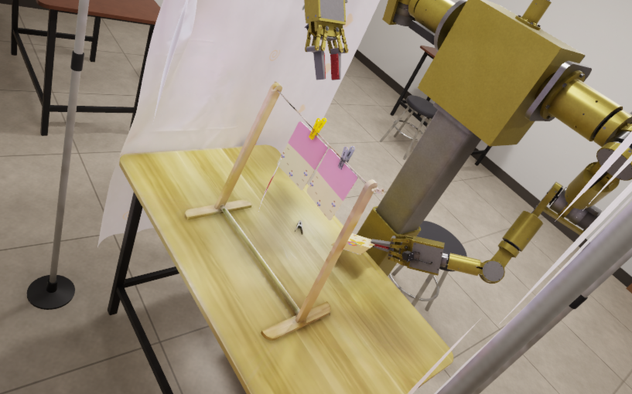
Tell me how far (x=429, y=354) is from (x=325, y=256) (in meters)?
0.405

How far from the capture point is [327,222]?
1531 mm

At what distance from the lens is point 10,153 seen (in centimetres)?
221.7

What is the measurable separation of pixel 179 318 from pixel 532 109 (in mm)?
1532

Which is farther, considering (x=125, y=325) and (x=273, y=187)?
(x=125, y=325)

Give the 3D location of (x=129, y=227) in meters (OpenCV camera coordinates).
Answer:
(-0.620, 0.101, 1.514)

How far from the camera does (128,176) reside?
1.324 meters

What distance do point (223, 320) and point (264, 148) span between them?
809 millimetres

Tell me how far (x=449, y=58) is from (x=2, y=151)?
83.85 inches

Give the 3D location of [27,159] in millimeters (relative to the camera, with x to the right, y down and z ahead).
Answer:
(-1418, -185, 2229)

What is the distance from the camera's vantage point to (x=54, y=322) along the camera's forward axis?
1683 mm

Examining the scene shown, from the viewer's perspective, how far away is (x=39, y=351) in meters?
1.587

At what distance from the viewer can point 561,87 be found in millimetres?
1081

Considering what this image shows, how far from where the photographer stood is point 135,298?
1885 mm

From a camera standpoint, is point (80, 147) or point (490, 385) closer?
point (490, 385)

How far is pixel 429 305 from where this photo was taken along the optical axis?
98.22 inches

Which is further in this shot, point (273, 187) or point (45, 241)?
point (45, 241)
